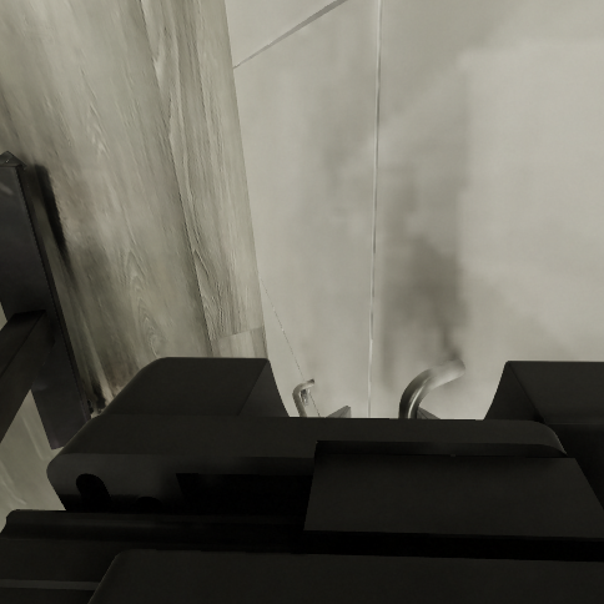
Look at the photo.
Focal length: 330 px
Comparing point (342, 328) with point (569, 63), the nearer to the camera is point (569, 63).
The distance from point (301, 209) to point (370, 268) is fifteen centimetres.
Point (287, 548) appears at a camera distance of four centimetres.
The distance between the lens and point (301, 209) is thirty-three centimetres.
